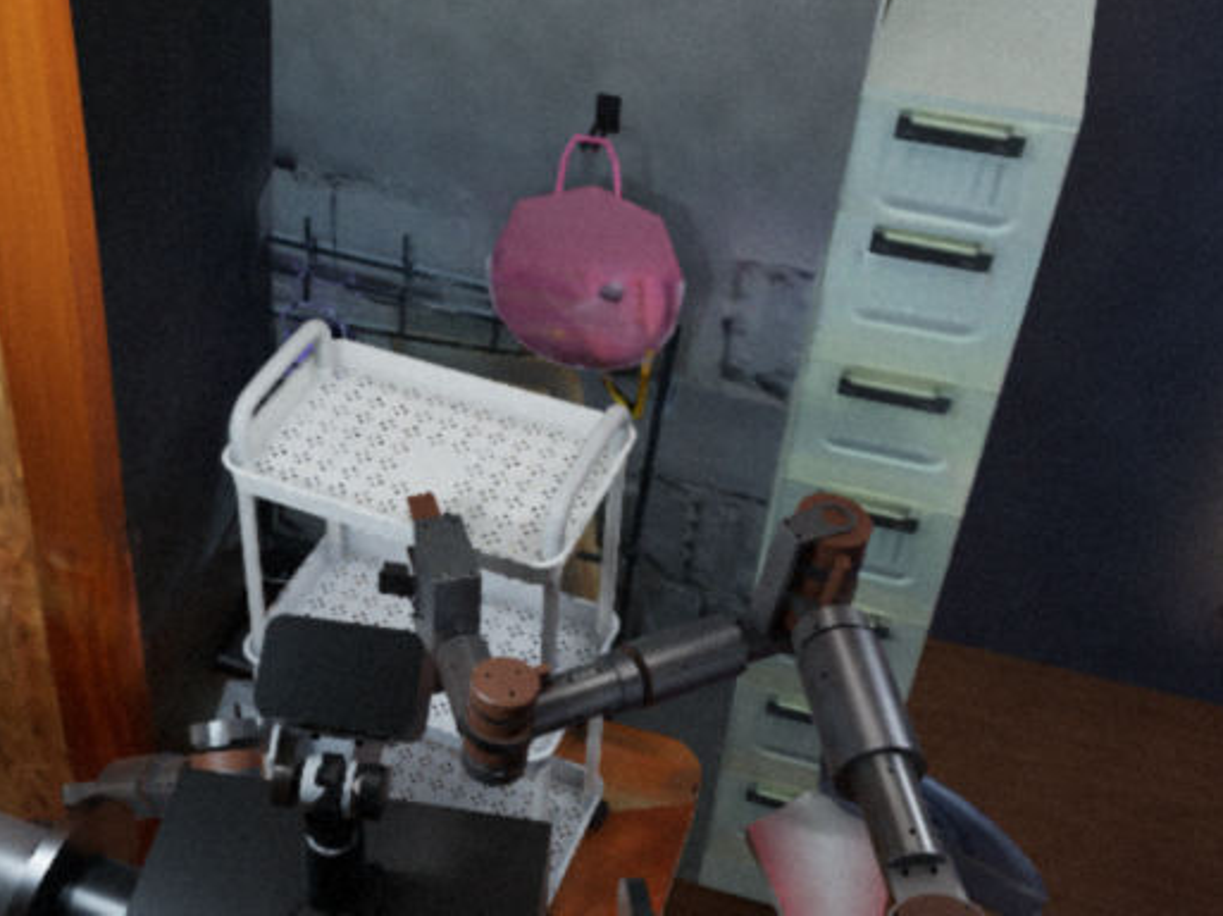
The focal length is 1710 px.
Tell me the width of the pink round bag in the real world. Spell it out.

Twenty-three centimetres

